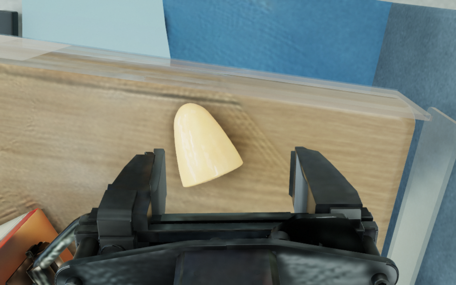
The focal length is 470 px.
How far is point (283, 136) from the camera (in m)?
0.280
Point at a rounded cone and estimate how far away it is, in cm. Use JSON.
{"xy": [209, 155], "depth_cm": 25.2}
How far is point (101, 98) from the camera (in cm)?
27.8
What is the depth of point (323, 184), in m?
0.159
